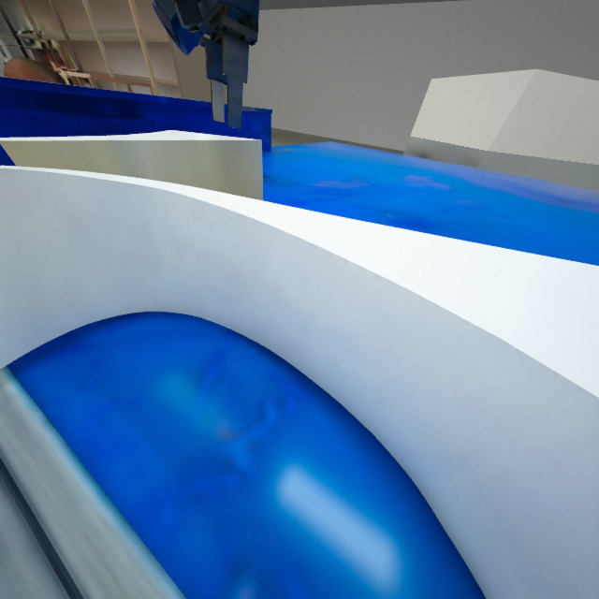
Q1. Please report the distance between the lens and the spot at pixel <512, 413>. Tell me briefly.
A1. I'd say 65 millimeters.

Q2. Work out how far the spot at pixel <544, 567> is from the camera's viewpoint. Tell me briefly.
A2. 69 millimeters.

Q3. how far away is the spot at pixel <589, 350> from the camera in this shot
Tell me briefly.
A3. 60 millimeters.

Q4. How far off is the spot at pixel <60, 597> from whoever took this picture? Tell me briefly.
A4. 81 millimeters from the camera.

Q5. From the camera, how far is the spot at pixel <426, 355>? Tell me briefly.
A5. 80 millimeters or so.

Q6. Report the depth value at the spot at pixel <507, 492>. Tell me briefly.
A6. 74 millimeters from the camera.

